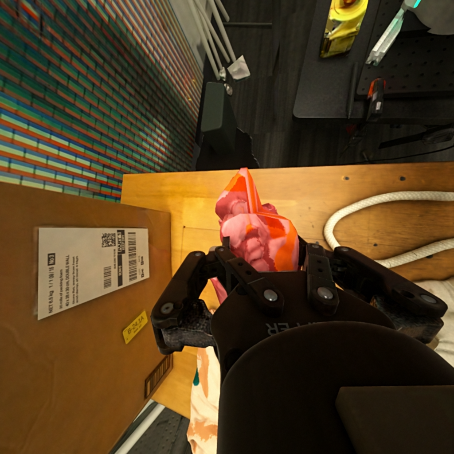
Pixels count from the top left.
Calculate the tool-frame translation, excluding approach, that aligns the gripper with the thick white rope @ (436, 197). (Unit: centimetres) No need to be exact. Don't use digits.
Right twenty-nine centimetres, up four centimetres.

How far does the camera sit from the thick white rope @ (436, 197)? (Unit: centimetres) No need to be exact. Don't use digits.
Twenty-three centimetres.

